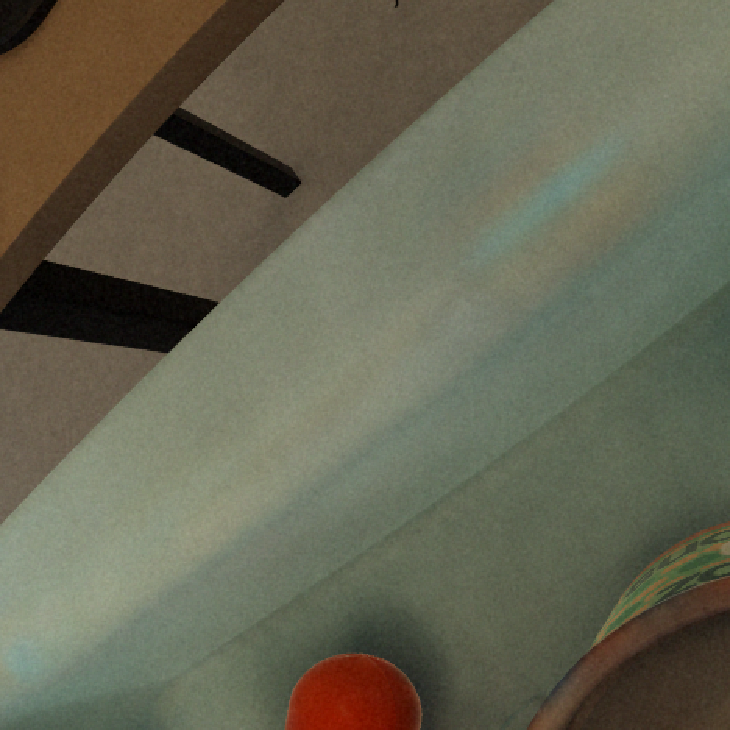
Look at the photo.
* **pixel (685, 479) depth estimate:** 0.127 m
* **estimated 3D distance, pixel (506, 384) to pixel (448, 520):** 0.052 m
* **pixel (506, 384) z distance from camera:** 0.103 m
